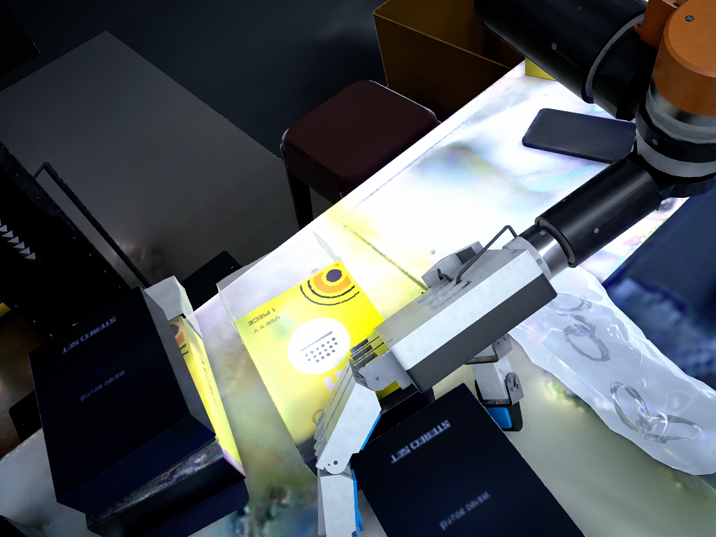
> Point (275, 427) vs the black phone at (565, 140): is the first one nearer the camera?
Yes.
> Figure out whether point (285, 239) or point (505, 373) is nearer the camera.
In this photo, of point (505, 373) and point (285, 239), the one closer to the camera is point (505, 373).
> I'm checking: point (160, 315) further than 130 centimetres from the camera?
No.
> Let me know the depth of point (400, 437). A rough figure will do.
Point (400, 437) sits 50 centimetres from the camera.
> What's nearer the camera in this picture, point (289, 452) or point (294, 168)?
Point (289, 452) and point (294, 168) differ in depth, and the closer of them is point (289, 452).
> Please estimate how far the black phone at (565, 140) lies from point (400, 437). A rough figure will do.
Straight-line distance, the black phone at (565, 140) to point (400, 437): 44 centimetres.
